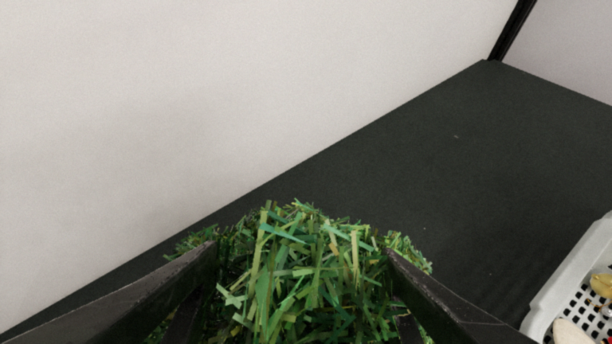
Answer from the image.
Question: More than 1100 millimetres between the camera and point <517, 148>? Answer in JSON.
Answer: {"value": false}

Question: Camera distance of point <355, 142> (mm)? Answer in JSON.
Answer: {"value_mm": 511}

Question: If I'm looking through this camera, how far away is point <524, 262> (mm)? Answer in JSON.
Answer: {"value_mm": 346}

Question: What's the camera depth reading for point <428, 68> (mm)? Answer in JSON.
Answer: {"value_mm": 554}

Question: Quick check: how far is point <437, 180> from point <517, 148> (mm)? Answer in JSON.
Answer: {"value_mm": 184}

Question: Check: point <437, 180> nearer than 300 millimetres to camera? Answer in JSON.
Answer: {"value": false}

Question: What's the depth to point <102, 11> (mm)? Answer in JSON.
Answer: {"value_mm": 201}

